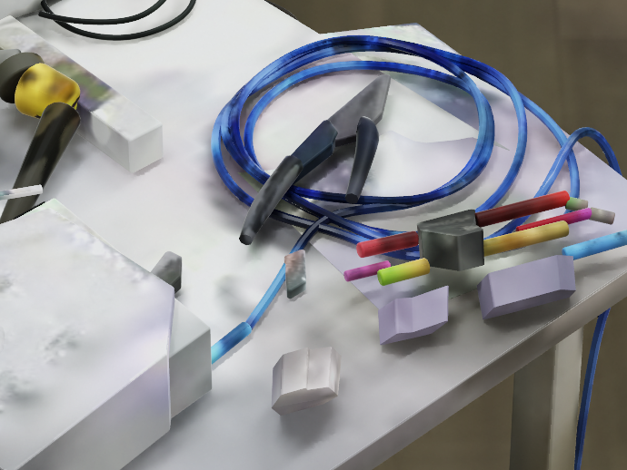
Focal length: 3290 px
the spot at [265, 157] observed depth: 7.1 ft
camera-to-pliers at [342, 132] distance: 7.1 ft
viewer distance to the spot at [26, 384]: 6.2 ft
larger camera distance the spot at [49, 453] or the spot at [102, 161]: the spot at [102, 161]
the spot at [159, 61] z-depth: 7.4 ft
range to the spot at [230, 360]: 6.6 ft
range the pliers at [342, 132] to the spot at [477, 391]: 0.8 ft
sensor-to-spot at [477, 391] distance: 6.6 ft
